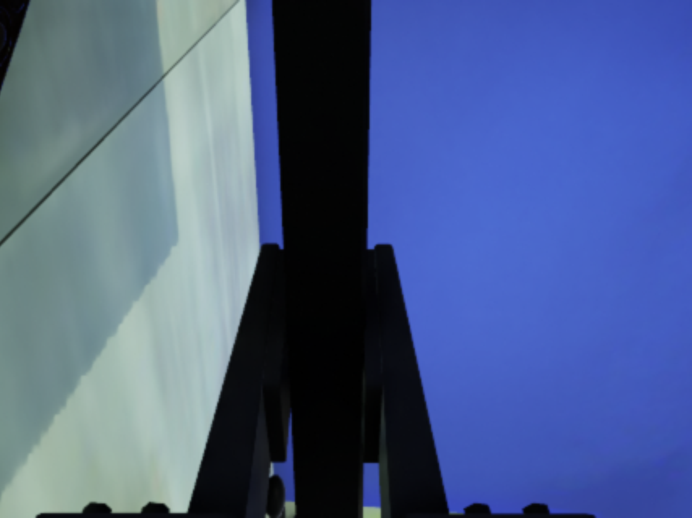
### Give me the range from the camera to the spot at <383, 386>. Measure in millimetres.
114 mm

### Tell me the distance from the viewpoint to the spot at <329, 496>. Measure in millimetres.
144 mm

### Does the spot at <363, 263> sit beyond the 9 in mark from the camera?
no

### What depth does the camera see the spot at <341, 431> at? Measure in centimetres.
13.6 cm

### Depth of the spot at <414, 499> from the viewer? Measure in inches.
3.8 in

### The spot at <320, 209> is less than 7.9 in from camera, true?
yes

